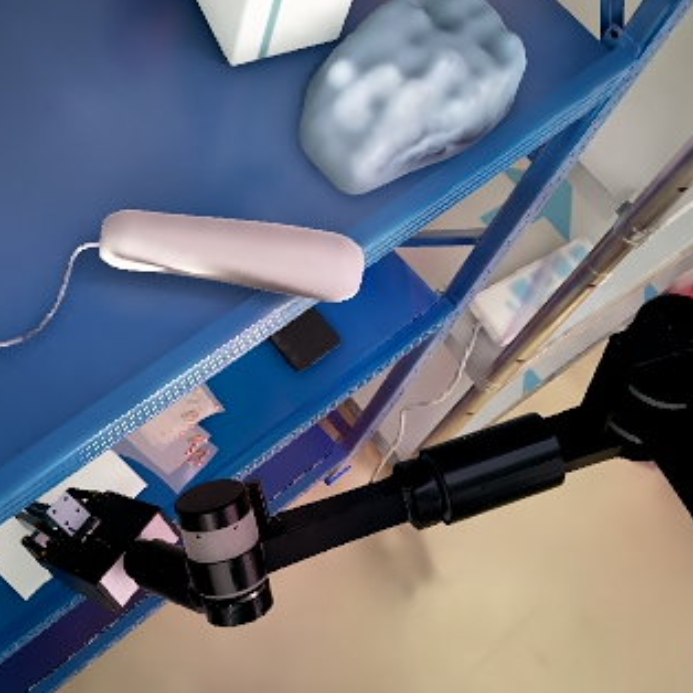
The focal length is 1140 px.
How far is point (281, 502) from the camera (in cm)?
187.5
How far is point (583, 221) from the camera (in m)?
1.792
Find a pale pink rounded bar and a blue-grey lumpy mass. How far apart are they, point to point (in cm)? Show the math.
Pale pink rounded bar: at (204, 254), depth ≈ 80.1 cm
Blue-grey lumpy mass: at (365, 109), depth ≈ 90.3 cm
Offset in the image plane ≈ 17.1 cm
Depth offset = 90.3 − 80.1 = 10.2 cm
Straight-line distance = √(offset in the image plane² + depth offset²) = √(17.1² + 10.2²) = 19.9 cm
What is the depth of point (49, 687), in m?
1.686
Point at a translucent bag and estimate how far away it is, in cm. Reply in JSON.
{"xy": [182, 444], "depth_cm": 129.0}
